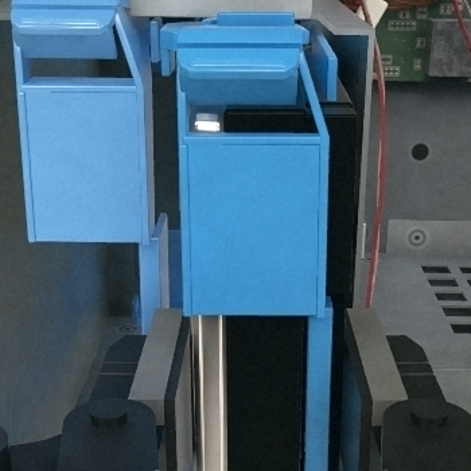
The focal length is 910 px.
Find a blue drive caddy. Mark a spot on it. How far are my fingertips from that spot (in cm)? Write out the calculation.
Where the fingertips would meet: at (265, 374), depth ~ 15.9 cm
Blue drive caddy: at (284, 413), depth ~ 14.2 cm
Ahead = object depth - fingertip depth = 14.2 - 15.9 = -1.7 cm
Right of the fingertips ~ 0.3 cm
Down from the fingertips ~ 0.4 cm
Straight-line distance = sqrt(ahead**2 + right**2 + down**2) = sqrt((-1.7)**2 + 0.3**2 + 0.4**2) = 1.8 cm
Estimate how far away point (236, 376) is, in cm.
14.0
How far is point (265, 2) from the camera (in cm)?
15.1
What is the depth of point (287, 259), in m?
0.131
